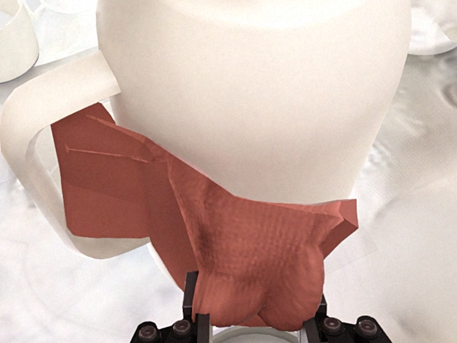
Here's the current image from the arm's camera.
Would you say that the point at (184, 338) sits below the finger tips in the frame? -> Yes.
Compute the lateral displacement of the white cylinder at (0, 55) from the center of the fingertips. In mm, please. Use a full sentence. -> Lining my fingers up with the white cylinder at (0, 55) takes a sideways move of 227 millimeters to the left.
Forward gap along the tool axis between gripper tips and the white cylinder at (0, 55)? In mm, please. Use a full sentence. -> Only counting the approach direction, the white cylinder at (0, 55) is forward of the fingertip plane by 347 millimeters.
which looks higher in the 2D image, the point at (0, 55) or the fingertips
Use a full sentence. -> In the 2D image, the point at (0, 55) appears higher than the fingertips.
